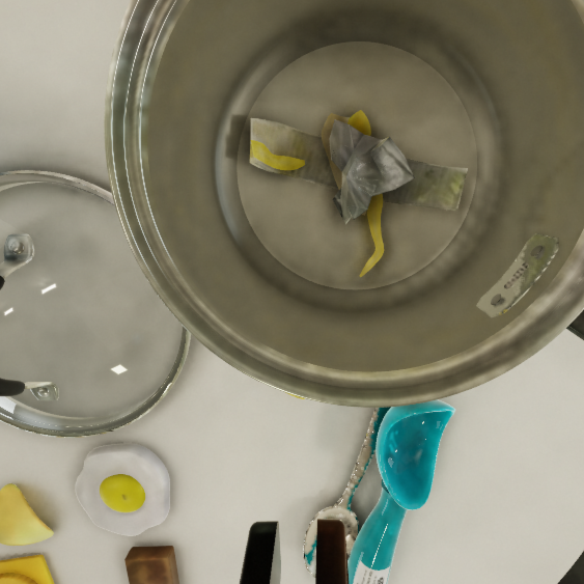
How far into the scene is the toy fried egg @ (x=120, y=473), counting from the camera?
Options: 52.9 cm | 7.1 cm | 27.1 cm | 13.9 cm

27.1 cm

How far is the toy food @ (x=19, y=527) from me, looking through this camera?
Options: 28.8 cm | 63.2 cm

28.8 cm

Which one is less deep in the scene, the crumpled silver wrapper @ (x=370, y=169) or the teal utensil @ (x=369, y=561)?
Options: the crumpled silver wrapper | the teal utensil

the crumpled silver wrapper

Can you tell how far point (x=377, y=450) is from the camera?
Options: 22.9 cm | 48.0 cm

22.9 cm

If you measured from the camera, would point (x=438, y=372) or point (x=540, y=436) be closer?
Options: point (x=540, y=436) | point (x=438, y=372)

point (x=438, y=372)

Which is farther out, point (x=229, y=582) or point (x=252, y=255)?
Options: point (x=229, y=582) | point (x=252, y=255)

point (x=229, y=582)

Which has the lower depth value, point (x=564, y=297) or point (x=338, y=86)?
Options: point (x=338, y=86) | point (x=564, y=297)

point (x=564, y=297)

